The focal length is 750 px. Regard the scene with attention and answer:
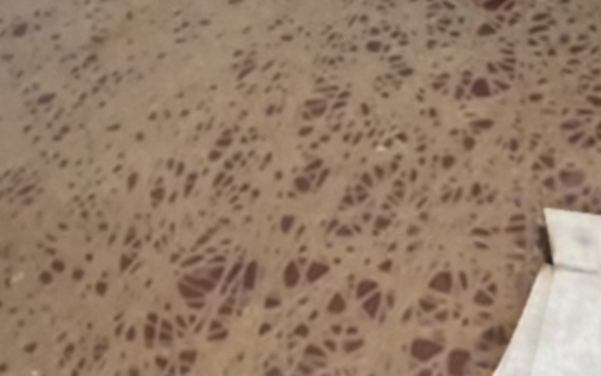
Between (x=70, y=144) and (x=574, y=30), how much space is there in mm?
247

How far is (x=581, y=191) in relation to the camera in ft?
0.945

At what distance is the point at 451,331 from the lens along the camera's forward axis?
10.49 inches

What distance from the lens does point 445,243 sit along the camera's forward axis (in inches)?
11.38

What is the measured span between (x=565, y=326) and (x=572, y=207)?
5.6cm

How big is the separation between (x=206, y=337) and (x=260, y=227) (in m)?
0.051

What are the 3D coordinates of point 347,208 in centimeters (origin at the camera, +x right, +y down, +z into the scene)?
(2.0, 0.9, 31.1)

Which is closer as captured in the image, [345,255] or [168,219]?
[345,255]

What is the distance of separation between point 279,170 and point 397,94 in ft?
0.215

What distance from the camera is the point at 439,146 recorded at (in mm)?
319

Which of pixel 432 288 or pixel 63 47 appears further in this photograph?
pixel 63 47

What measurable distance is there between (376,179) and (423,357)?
3.30 inches

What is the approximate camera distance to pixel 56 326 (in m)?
0.311

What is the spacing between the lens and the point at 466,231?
0.290m

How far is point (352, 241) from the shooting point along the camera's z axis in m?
0.300

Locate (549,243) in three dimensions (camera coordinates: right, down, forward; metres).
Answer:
(0.091, 0.020, 0.266)

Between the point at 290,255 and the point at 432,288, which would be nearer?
the point at 432,288

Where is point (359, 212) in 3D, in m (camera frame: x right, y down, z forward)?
(0.024, 0.010, 0.308)

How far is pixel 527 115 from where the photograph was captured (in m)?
0.318

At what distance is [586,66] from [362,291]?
0.483ft

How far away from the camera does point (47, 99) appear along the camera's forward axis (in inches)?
15.69

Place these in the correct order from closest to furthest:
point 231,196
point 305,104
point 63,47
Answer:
1. point 231,196
2. point 305,104
3. point 63,47

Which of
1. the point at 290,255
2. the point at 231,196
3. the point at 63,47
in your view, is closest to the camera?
the point at 290,255
